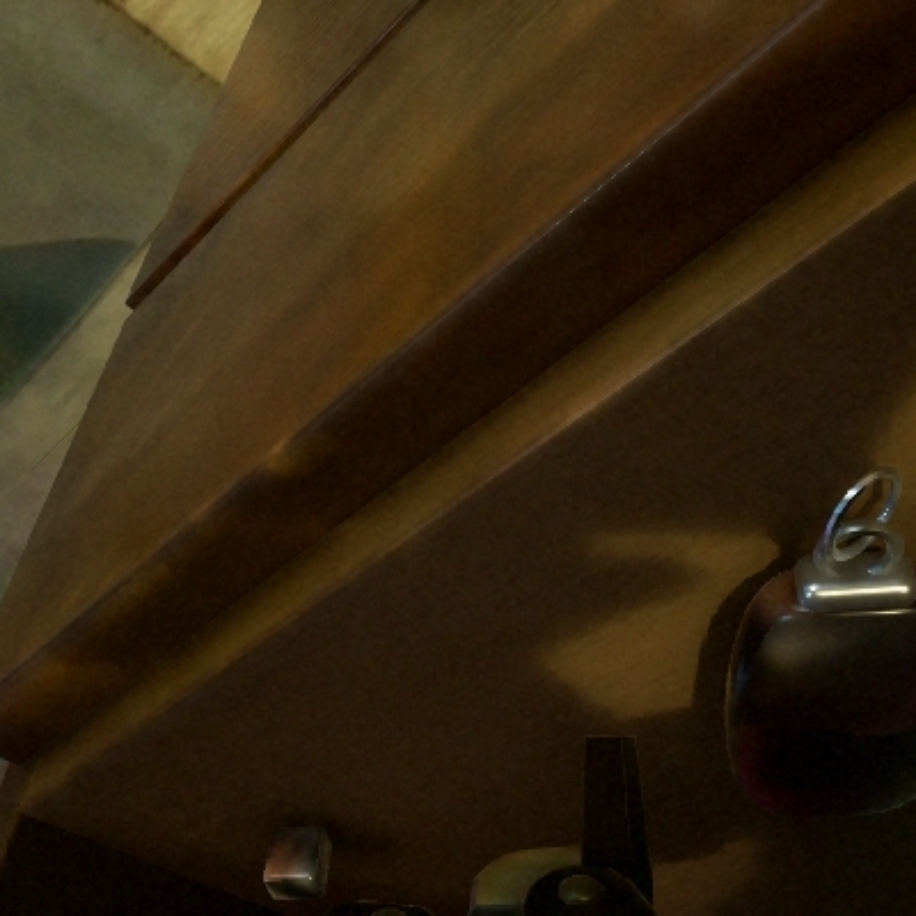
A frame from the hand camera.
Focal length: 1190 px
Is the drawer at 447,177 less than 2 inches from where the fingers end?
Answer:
no
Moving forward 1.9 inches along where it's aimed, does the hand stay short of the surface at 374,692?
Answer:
no
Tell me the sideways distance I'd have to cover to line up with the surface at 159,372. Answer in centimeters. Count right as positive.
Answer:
-12.2
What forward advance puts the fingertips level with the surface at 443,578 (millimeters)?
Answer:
7
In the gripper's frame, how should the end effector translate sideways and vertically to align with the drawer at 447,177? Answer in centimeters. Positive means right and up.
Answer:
-5.4, 8.3
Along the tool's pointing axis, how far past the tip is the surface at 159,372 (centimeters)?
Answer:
8.8
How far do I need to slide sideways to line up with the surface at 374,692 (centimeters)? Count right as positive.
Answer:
-6.6
